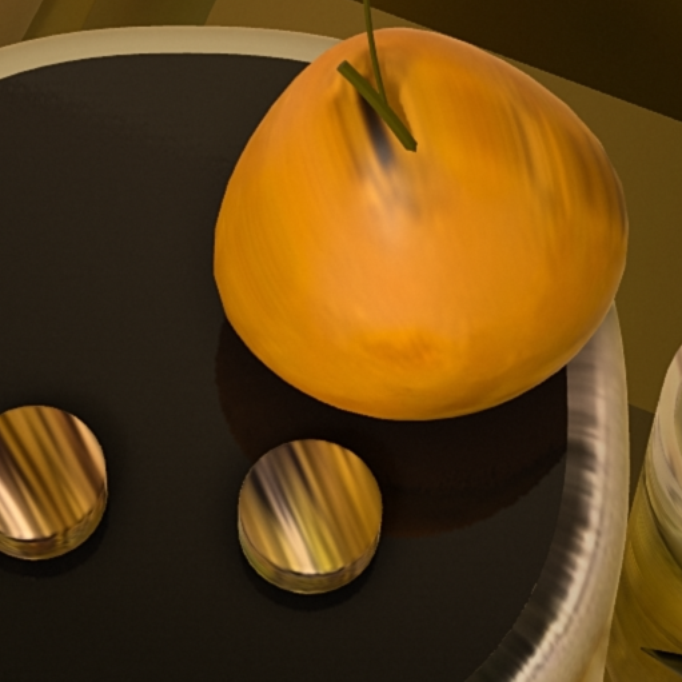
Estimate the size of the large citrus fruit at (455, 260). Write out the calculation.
Real size ≈ 9.1 cm
Edges: (256, 128), (583, 345)
Apparent size = √((583 − 256)² + (345 − 128)²) = 392 px
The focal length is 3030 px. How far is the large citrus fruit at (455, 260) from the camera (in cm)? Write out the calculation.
Distance from the camera = focal length × real size / apparent size = 3030 × 9.1 / 392 = 70.3 cm
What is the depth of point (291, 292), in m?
0.69
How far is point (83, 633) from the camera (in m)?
0.71
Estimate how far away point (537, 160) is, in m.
0.69
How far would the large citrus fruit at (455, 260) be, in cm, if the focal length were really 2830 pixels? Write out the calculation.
Distance from the camera = focal length × real size / apparent size = 2830 × 9.1 / 392 = 65.7 cm
